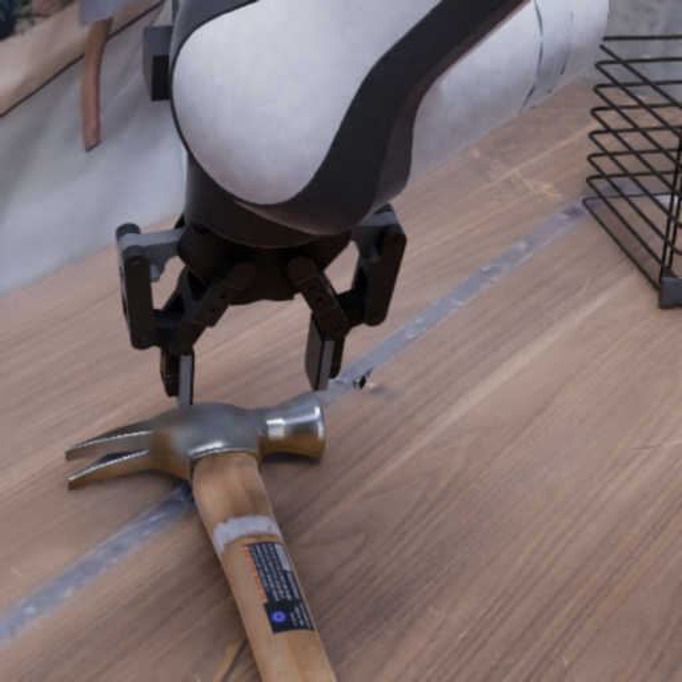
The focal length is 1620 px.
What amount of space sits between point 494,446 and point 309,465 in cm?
11.6

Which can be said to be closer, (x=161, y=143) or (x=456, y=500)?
(x=456, y=500)

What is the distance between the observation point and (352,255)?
1228mm

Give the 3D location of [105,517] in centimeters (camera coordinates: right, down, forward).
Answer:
(-13.2, 9.9, 90.7)

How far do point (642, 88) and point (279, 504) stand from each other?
0.810m

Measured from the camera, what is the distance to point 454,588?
0.858m

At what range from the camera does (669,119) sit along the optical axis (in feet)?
4.980

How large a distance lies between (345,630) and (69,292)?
1.406 feet

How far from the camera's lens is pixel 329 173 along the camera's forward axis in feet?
1.734

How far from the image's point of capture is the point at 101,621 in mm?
824

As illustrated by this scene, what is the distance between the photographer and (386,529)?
0.904m

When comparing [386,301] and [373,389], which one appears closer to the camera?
[386,301]

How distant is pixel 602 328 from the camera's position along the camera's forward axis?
113.1 cm

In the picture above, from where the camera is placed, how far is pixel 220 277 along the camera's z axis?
75.4 cm

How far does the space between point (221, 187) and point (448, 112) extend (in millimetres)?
82

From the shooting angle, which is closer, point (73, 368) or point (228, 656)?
point (228, 656)

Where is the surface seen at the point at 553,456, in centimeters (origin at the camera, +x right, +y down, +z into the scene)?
(12.9, 7.0, 97.8)
